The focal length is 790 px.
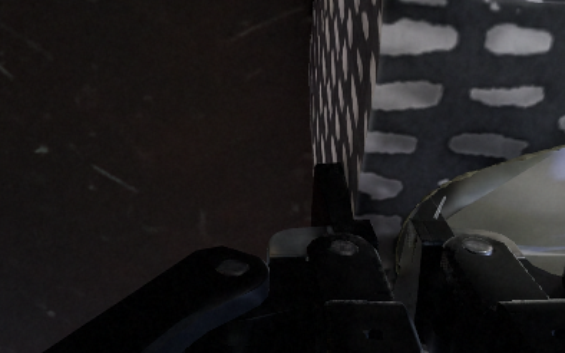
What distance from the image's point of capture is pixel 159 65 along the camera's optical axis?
0.938 ft

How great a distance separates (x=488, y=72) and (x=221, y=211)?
0.225 meters

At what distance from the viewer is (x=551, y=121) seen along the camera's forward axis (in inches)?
4.98

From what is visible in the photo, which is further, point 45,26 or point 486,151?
point 45,26

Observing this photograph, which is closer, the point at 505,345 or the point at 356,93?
the point at 505,345

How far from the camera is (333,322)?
100 mm

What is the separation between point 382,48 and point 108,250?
259 millimetres

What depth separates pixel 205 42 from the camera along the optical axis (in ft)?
0.914

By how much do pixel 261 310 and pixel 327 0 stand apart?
10.0 centimetres

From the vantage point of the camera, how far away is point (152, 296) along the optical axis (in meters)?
0.112

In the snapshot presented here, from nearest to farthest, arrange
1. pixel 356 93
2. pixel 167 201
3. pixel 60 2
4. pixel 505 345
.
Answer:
pixel 505 345 < pixel 356 93 < pixel 60 2 < pixel 167 201

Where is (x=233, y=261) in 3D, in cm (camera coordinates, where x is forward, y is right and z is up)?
(12.2, -0.8, -1.3)

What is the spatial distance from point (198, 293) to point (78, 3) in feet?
0.601

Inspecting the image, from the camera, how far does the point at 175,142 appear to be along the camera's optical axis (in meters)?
0.311

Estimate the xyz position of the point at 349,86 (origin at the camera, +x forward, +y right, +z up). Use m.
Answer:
(0.154, 0.013, 0.018)

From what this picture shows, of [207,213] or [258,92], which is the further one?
[207,213]

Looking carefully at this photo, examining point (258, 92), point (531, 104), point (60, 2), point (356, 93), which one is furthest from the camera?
point (258, 92)

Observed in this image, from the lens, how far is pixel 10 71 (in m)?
0.289

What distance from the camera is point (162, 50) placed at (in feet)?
0.924

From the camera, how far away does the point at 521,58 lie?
0.118 m

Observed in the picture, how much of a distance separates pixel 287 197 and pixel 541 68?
0.214 m

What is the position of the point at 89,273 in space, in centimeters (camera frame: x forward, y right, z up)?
(36.6, -9.0, -4.5)
